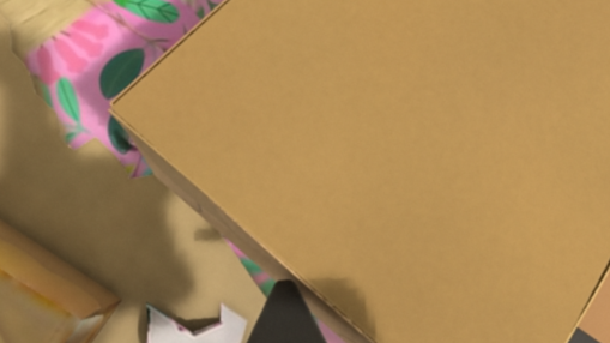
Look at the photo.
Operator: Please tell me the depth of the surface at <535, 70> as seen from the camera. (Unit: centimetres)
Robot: 11.1
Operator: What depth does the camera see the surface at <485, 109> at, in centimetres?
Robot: 10.6
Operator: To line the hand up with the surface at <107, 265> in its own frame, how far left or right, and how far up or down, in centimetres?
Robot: left: 9.4; down: 7.0
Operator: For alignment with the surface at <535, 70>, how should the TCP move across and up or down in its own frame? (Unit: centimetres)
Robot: right: 6.7; up: 5.1
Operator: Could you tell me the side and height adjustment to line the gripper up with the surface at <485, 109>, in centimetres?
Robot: right: 5.1; up: 4.3
